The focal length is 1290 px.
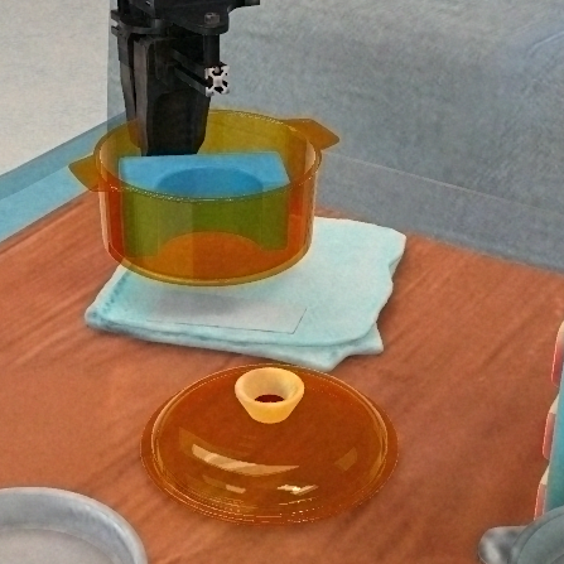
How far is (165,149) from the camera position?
533mm

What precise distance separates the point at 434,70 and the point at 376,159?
0.198ft

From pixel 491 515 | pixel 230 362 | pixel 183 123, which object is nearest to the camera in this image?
pixel 491 515

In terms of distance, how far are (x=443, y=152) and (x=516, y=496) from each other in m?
0.283

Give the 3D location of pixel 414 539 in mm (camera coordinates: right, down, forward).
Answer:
(41, 81, 404)

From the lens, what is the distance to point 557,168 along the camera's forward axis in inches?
25.20

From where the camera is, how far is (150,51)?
50.3 centimetres

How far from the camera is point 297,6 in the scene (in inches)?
27.29

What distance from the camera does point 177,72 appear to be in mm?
502

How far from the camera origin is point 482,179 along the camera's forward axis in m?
0.663

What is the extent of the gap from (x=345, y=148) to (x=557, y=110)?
0.401ft

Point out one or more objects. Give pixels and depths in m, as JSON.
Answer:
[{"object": "orange pot lid", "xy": [232, 471], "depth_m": 0.411}]

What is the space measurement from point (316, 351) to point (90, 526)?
174 mm

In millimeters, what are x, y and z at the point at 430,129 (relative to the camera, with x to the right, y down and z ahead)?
(77, -79, 670)

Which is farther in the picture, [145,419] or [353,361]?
[353,361]

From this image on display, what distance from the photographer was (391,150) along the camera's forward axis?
68.5 cm

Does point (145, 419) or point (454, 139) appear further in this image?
point (454, 139)

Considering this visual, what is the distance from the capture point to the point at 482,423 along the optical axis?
459 millimetres
